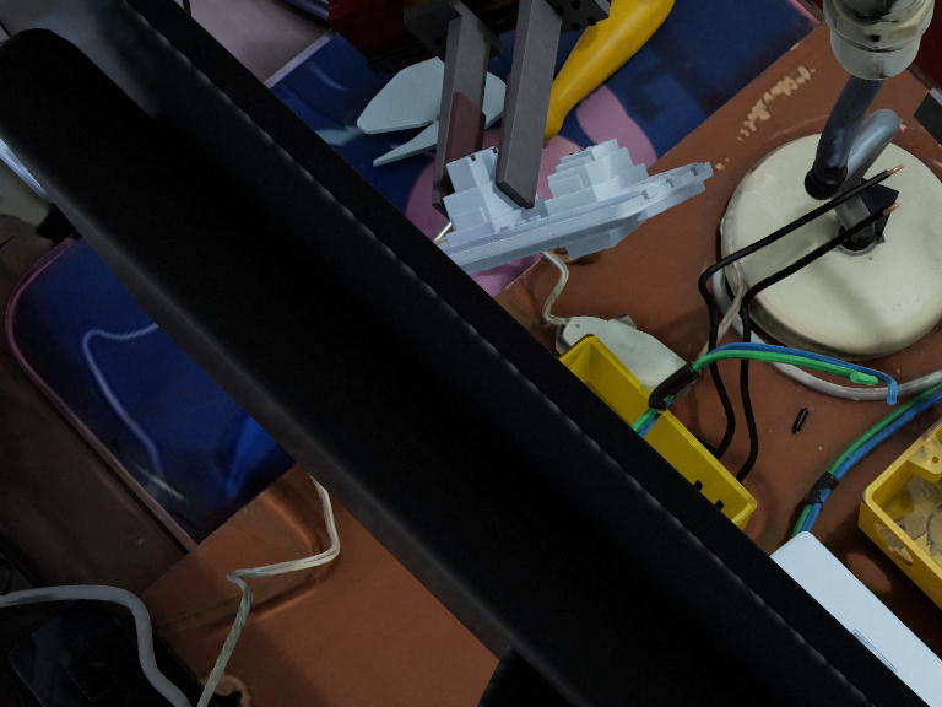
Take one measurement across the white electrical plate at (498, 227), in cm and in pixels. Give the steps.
True size: about 10.6 cm
Edges: (448, 214), (713, 173)
Size in pixels = sqrt((713 - 448)^2 + (214 - 173)^2) = 268 px
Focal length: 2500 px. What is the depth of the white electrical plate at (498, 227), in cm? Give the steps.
Depth = focal length * true size / size in pixels = 2500 * 10.6 / 268 = 98.9 cm
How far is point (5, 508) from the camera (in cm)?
112.6
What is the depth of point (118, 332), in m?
1.156
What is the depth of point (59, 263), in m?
1.167
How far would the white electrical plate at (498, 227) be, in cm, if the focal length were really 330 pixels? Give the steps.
Depth = focal length * true size / size in pixels = 330 * 10.6 / 268 = 13.1 cm
